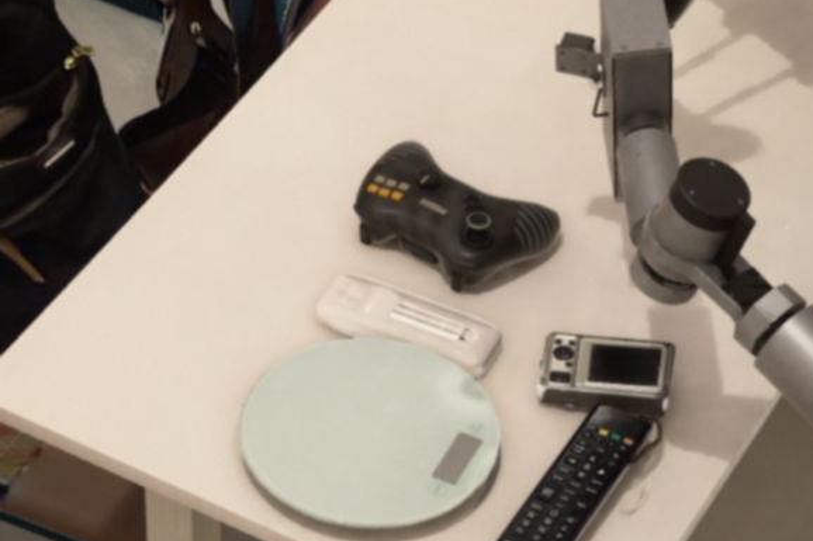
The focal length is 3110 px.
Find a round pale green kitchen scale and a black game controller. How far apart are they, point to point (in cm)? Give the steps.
Round pale green kitchen scale: at (390, 418), depth ≈ 225.0 cm
Black game controller: at (383, 201), depth ≈ 238.1 cm
Difference across the image ≈ 16.5 cm
Depth difference = 238.1 - 225.0 = 13.1 cm
Straight-line distance = sqrt(difference across the image^2 + depth difference^2) = sqrt(16.5^2 + 13.1^2) = 21.1 cm
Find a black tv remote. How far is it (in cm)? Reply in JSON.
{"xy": [559, 516], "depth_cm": 219.4}
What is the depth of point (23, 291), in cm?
265.2
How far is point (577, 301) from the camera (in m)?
2.377
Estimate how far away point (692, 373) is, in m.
2.331
